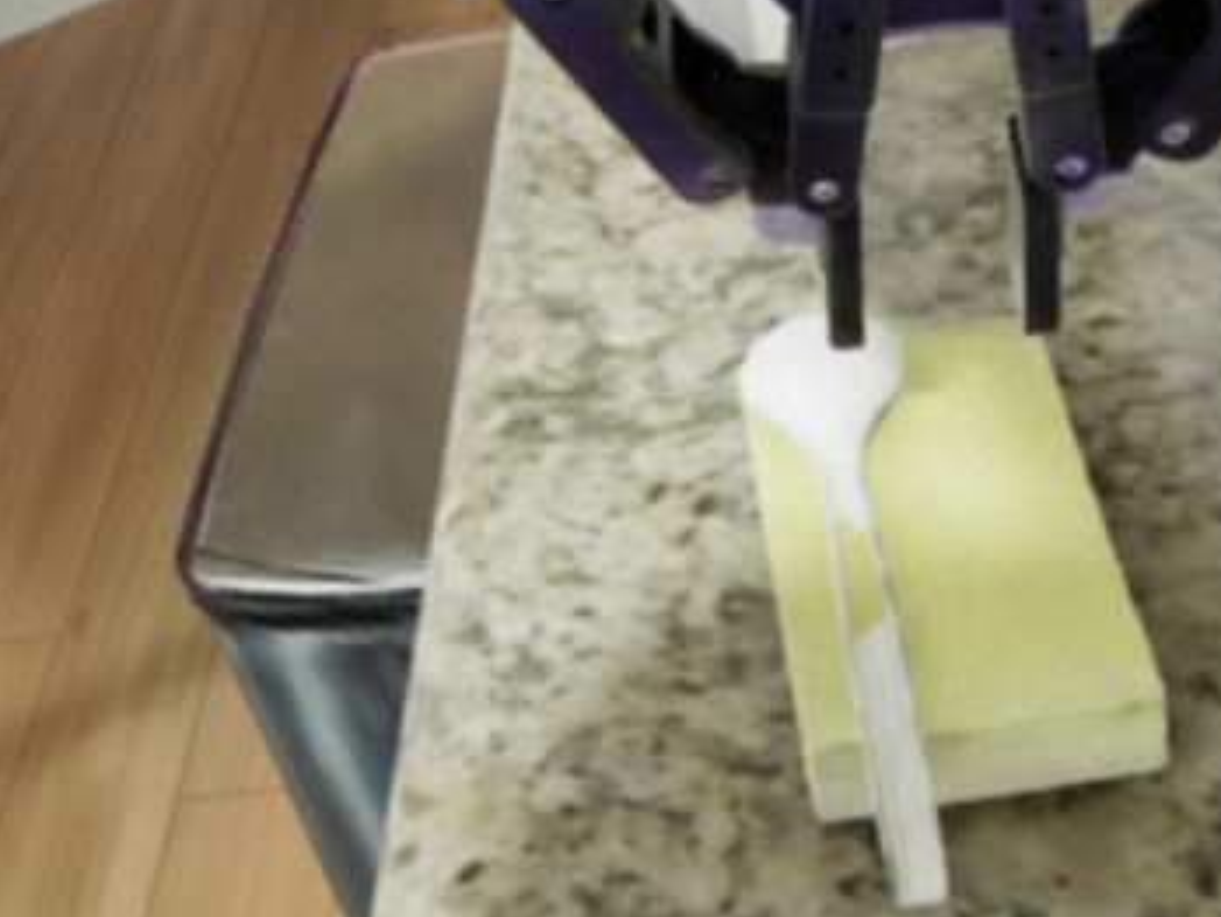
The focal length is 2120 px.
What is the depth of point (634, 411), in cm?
50.4
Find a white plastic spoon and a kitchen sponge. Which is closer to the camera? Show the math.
White plastic spoon: pixel (778, 372), depth ≈ 45.7 cm
Kitchen sponge: pixel (1051, 677), depth ≈ 39.1 cm
Compare the depths: 39.1 < 45.7
Closer: kitchen sponge
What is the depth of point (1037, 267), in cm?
37.4
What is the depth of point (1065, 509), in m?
0.424
